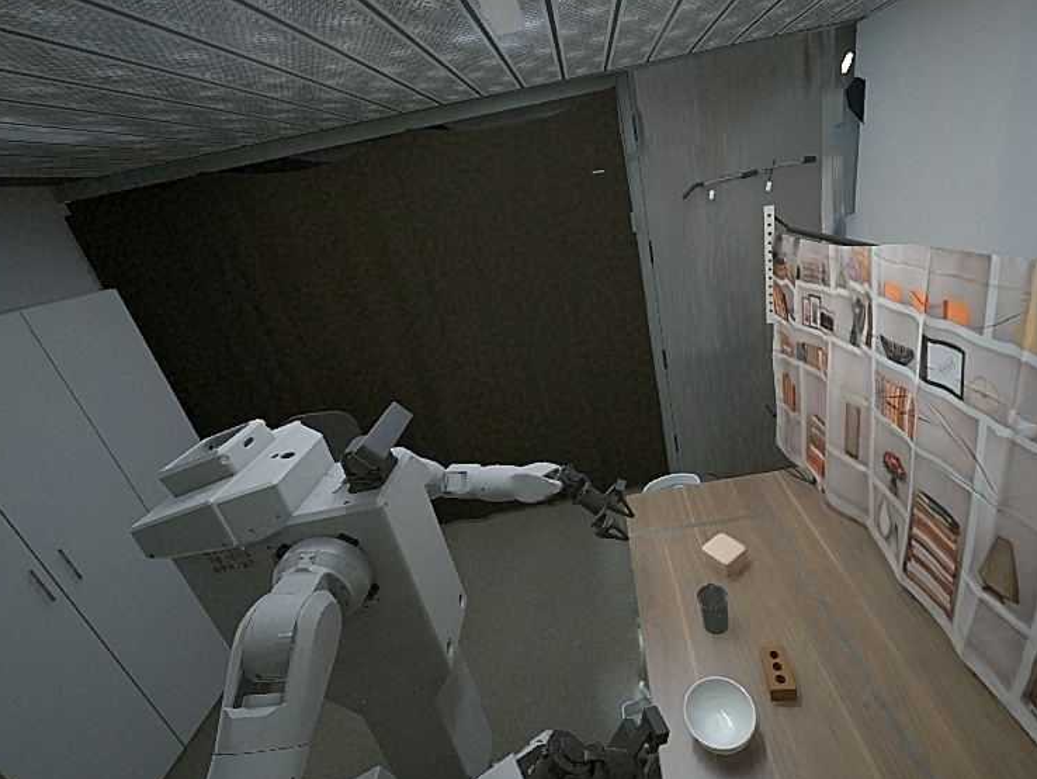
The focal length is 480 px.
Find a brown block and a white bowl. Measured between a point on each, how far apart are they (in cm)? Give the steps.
Brown block: pixel (777, 658), depth: about 108.8 cm
White bowl: pixel (729, 710), depth: about 102.8 cm
Difference in the image plane: about 14.5 cm
Depth difference = 108.8 - 102.8 = 6.0 cm
Total distance = sqrt(difference in the image plane^2 + depth difference^2) = sqrt(14.5^2 + 6.0^2) = 15.7 cm
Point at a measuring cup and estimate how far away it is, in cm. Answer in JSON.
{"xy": [713, 592], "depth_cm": 124.2}
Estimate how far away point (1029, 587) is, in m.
0.85
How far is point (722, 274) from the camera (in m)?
2.78
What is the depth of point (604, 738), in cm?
184.8
